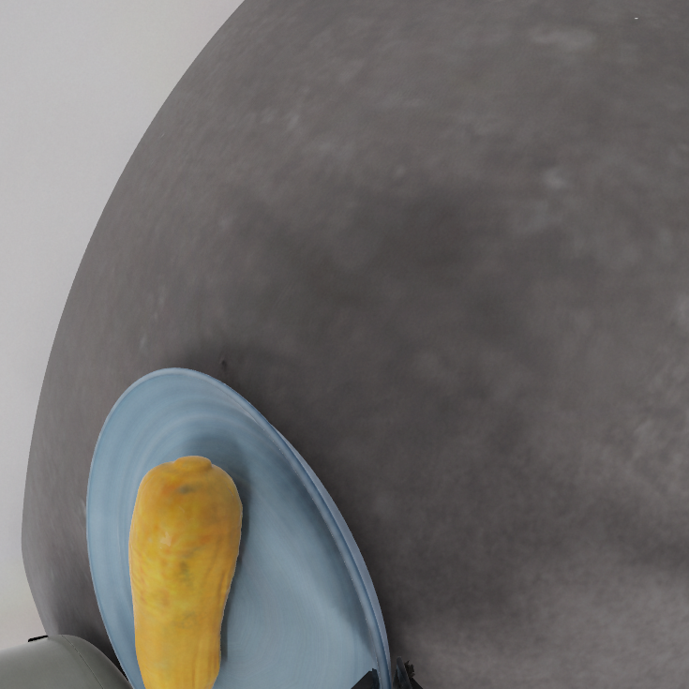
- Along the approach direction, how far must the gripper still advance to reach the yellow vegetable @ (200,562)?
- roughly 1.5 centimetres
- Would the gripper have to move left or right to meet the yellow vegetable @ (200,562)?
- left
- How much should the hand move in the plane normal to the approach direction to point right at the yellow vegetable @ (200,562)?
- left 6.2 centimetres, up 3.2 centimetres
